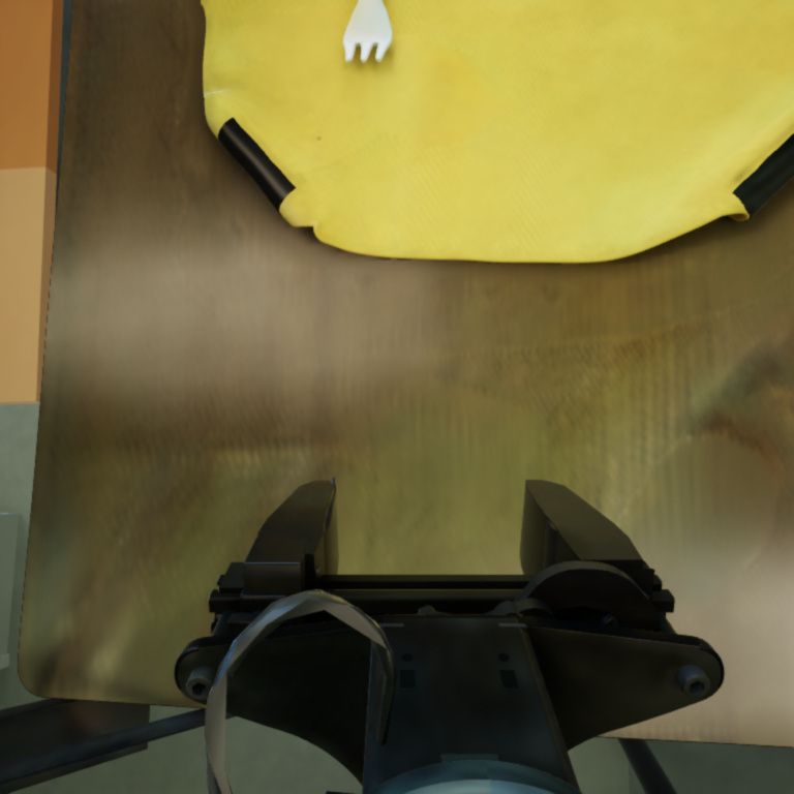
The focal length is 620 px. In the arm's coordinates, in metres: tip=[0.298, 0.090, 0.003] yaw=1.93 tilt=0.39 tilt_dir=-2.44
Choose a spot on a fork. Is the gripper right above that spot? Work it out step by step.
Fork: pixel (368, 14)
Spot straight below the gripper: (447, 504)
Offset right in the picture ≈ -0.035 m
Offset up in the picture ≈ 0.223 m
Picture right, in the arm's axes = (cos(yaw), sin(yaw)) = (cos(1.93), sin(1.93)) = (-0.352, 0.936)
Picture up, in the arm's axes = (-sin(yaw), cos(yaw)) = (-0.936, -0.352)
Move = offset right · picture right + offset up · picture up = -0.035 · (-0.352, 0.936) + 0.223 · (-0.936, -0.352) = (-0.196, -0.111) m
Goal = tip + move = (0.298, 0.090) + (-0.196, -0.111) = (0.102, -0.021) m
Length of the move = √((-0.196)² + (-0.111)²) = 0.225 m
Lined up (within 0.02 m)? 0.225 ≥ 0.02, so no
